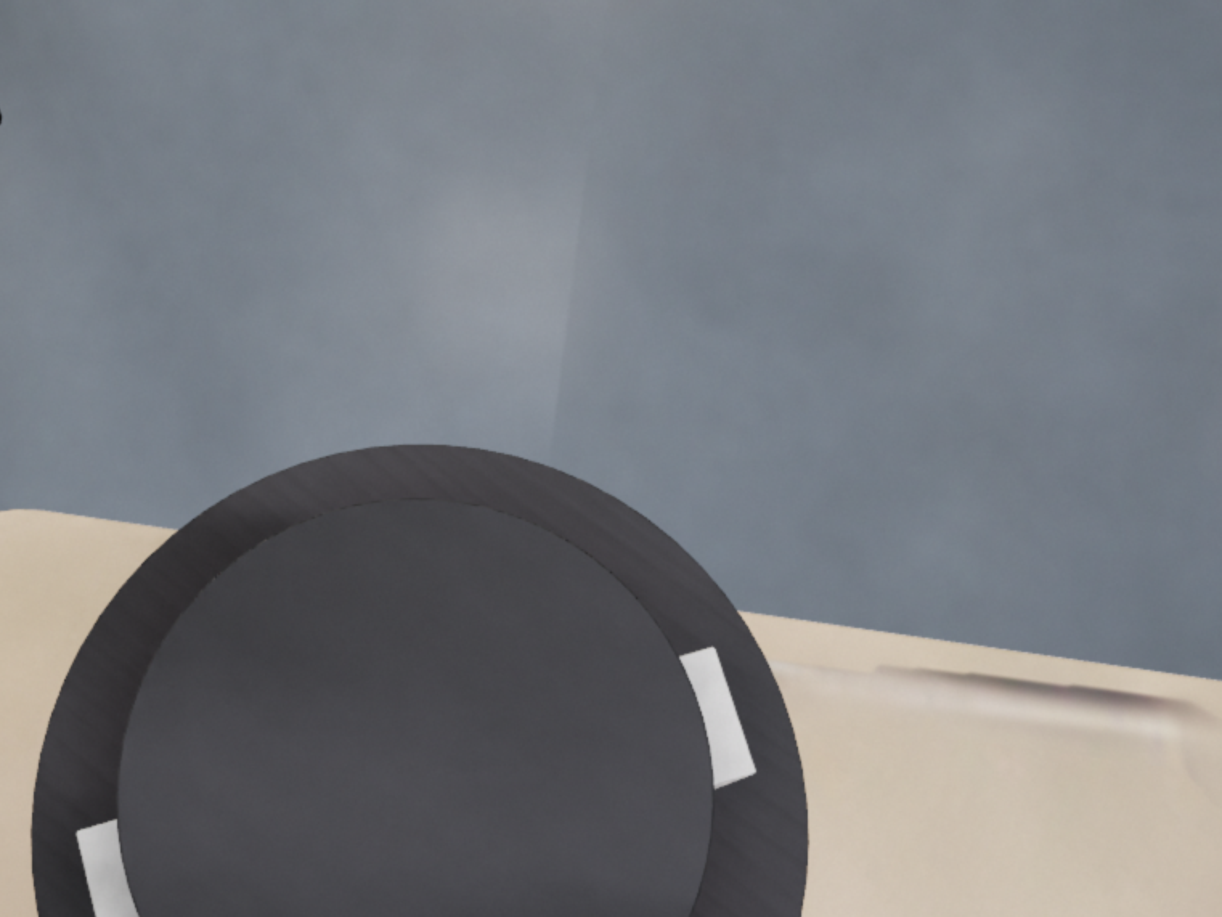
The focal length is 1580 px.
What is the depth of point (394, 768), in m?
0.18
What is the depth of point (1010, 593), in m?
1.38
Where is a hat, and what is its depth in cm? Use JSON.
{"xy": [582, 861], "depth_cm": 18.3}
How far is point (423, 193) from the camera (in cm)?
146.8
